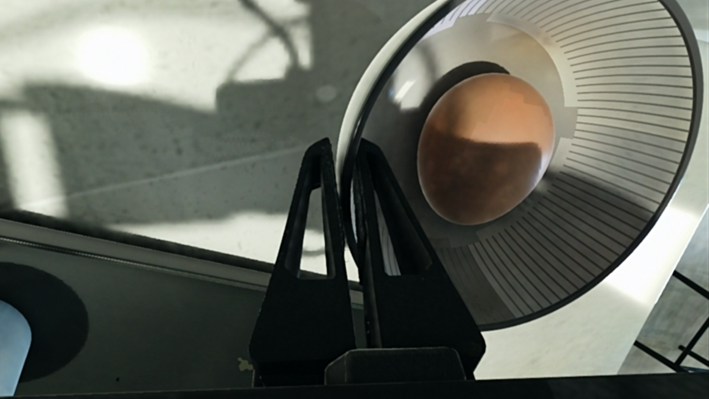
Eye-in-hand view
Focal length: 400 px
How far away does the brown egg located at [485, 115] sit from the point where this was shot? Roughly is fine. approximately 12 centimetres
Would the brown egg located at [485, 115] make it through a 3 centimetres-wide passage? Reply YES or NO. NO
